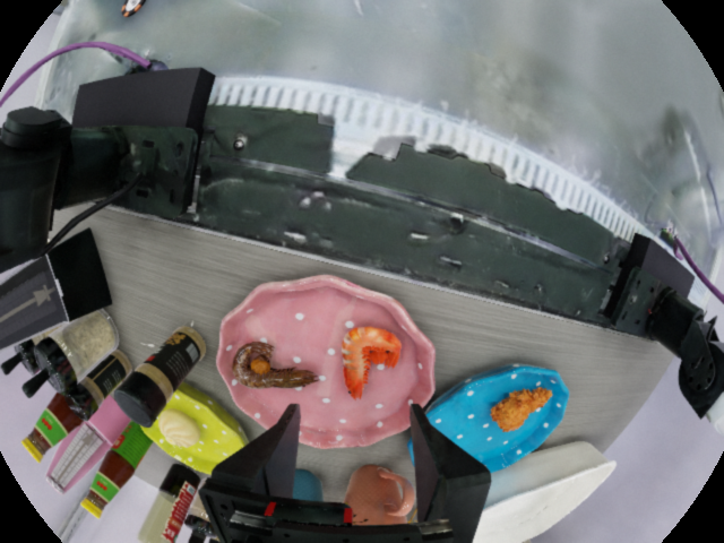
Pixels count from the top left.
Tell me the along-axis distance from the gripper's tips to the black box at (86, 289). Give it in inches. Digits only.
1.4
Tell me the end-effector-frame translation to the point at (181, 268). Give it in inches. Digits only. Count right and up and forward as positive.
(-6.3, 4.0, 2.4)
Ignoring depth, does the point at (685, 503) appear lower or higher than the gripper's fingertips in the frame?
lower
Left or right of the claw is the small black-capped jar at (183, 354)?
left
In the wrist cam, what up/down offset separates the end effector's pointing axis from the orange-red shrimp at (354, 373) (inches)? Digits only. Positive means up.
0.6
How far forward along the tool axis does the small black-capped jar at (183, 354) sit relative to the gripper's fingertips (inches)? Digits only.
2.0
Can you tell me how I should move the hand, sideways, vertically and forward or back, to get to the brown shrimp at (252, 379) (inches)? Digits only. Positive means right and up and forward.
(-3.6, 0.1, 2.6)
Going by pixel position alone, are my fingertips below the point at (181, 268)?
yes
